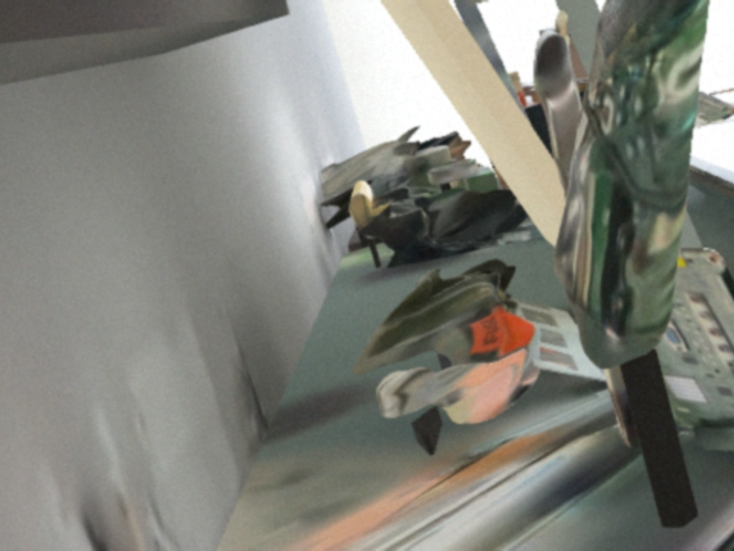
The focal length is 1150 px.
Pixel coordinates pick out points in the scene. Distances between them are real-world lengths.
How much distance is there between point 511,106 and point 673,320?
46.4 cm

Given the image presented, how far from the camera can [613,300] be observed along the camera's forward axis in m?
0.704

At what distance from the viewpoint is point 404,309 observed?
1150 mm

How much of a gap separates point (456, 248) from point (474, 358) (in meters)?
0.735

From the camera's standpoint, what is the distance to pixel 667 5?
0.698 metres

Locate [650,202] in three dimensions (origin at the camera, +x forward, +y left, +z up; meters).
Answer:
(0.692, -0.171, 0.044)

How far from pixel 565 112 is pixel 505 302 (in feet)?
1.441

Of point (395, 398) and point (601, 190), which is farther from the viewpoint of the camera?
point (395, 398)

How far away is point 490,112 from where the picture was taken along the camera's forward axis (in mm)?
1208

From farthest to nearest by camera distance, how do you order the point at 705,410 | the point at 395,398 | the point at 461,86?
the point at 461,86, the point at 395,398, the point at 705,410

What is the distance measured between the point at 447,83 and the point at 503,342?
53.3cm

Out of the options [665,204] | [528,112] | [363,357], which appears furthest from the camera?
[528,112]

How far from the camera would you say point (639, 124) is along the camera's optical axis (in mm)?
705

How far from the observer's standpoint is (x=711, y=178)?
134.6 centimetres

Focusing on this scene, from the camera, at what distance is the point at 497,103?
1205mm

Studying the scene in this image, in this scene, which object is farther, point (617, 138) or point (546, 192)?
point (546, 192)

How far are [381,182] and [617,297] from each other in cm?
125.0

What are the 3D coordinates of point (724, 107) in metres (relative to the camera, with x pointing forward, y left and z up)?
(1.997, -0.620, 0.291)

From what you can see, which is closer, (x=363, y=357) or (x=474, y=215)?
(x=363, y=357)

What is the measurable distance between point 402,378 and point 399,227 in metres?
0.841

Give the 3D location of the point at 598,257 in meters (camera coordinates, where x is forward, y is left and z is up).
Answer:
(0.725, -0.146, 0.011)

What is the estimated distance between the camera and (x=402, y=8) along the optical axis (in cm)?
137.1

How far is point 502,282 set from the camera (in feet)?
3.994
